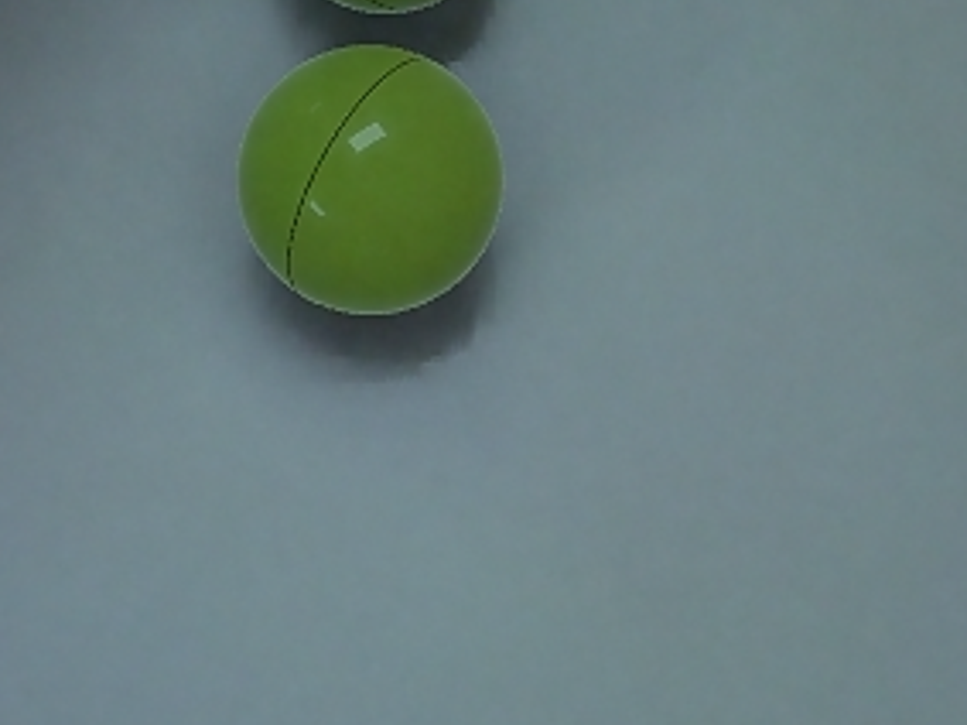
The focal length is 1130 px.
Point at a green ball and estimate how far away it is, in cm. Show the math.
Position in the image: (380, 128)
Edges: (276, 85), (464, 273)
Size in pixels = √((464 - 276)² + (273 - 85)²) = 266 px
Physical size ≈ 3.3 cm
Distance = focal length × physical size / size in pixels = 1130 × 3.3 / 266 = 14.0 cm
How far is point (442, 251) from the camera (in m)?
0.136
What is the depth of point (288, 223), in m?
0.134
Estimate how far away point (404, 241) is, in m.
0.133
